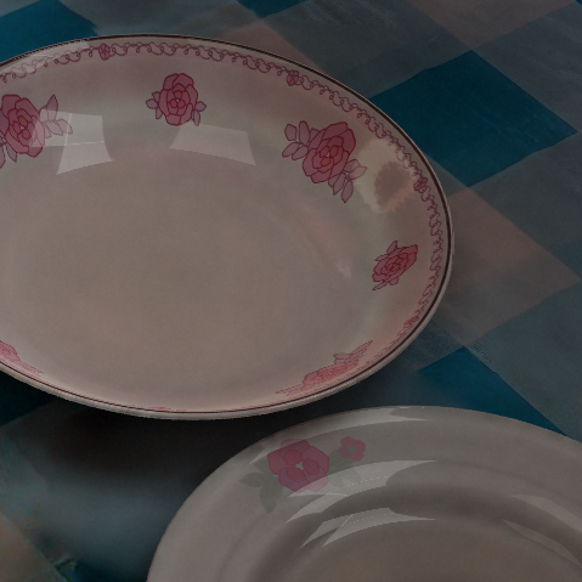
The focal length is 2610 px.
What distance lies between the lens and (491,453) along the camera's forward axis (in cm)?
78.8

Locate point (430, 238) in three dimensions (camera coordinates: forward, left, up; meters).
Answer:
(0.831, -0.044, 0.017)

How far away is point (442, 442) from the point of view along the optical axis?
789mm

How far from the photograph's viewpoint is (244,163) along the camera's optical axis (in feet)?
2.884

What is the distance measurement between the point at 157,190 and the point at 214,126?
0.031 metres

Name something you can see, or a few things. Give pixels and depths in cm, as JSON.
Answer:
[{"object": "white deep plate", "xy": [283, 191], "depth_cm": 87.3}]

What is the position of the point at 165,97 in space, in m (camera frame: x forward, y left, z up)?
(0.883, 0.042, 0.066)

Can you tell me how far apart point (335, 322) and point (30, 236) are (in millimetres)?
104

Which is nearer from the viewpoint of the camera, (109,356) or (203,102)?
(109,356)

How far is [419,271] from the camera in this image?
82.4 centimetres

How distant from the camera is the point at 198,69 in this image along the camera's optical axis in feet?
2.900

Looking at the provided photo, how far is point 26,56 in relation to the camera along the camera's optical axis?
86.8 centimetres

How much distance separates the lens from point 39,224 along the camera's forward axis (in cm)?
85.2

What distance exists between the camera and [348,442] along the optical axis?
0.784 m

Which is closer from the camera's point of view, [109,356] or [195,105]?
[109,356]

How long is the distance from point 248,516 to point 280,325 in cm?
9.1

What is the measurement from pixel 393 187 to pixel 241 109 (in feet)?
0.210
